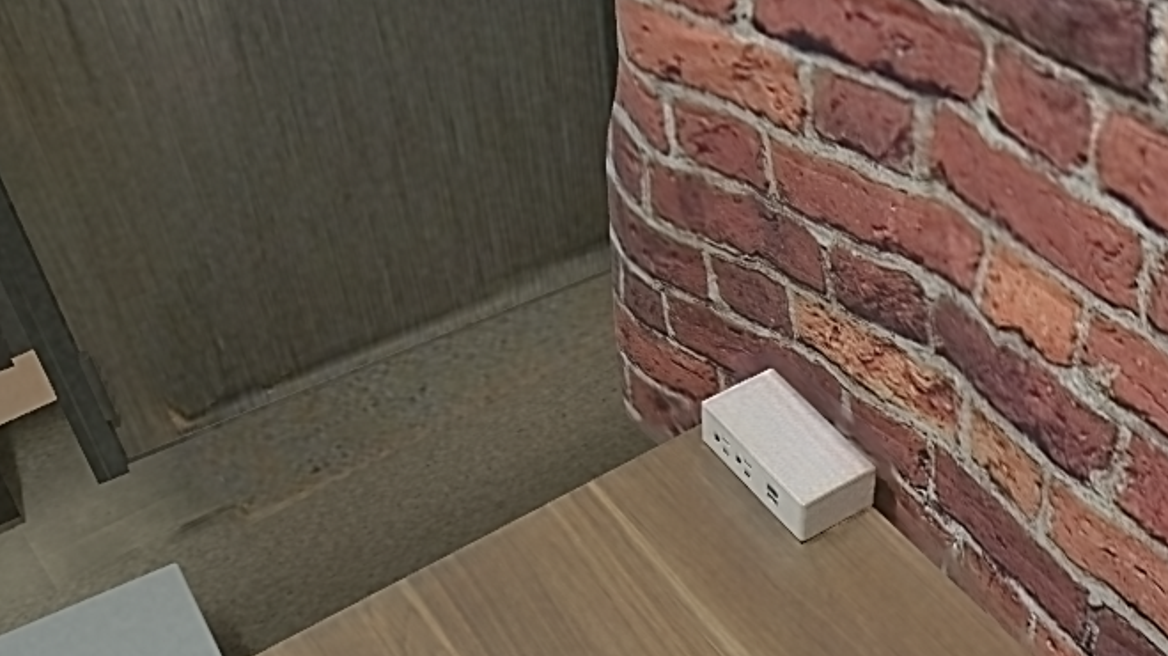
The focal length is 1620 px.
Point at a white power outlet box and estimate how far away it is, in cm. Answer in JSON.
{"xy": [773, 458], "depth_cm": 126.0}
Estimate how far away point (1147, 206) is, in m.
0.905
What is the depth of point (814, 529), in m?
1.257
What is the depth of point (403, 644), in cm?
120.5
